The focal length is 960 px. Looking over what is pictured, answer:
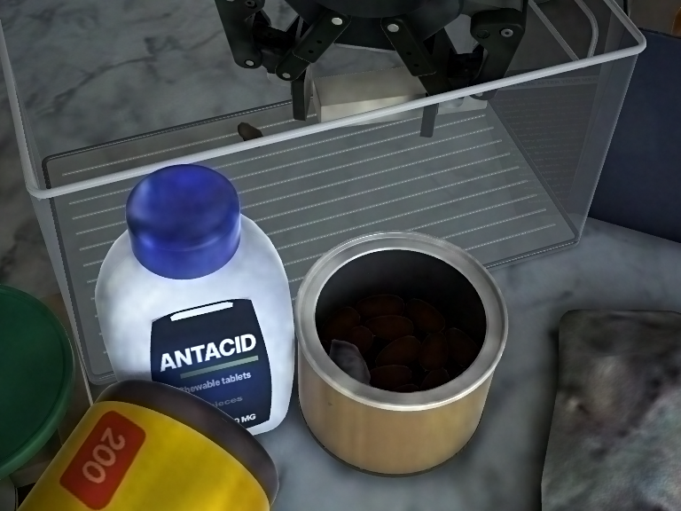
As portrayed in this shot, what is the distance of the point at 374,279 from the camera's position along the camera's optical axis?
433mm

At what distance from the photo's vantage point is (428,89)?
469 mm

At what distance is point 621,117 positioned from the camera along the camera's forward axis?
1.456ft

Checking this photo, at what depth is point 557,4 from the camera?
0.608 metres

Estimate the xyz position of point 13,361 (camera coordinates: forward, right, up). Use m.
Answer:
(0.360, -0.122, -0.040)

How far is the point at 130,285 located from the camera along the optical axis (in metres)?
0.329

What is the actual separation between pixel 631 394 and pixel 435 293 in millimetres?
94

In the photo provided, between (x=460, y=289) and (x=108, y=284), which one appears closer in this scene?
(x=108, y=284)

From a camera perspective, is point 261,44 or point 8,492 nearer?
point 8,492

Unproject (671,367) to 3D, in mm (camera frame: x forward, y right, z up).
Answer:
(399, 137, -46)

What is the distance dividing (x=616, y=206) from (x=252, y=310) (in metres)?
0.228

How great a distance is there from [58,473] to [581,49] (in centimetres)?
40.2

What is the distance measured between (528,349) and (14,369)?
227 mm

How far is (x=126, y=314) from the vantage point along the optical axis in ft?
1.090

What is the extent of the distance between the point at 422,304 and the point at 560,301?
7.7 centimetres

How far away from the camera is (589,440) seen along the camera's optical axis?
1.309 ft

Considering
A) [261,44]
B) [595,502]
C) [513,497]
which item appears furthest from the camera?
[261,44]

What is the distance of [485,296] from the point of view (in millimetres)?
391

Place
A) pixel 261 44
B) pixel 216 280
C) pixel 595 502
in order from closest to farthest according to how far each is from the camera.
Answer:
1. pixel 216 280
2. pixel 595 502
3. pixel 261 44

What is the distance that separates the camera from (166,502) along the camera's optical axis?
319 millimetres

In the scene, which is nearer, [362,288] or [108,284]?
[108,284]

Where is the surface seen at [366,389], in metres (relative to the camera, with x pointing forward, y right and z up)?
(0.364, 0.010, -0.050)

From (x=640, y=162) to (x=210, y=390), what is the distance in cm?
23.2
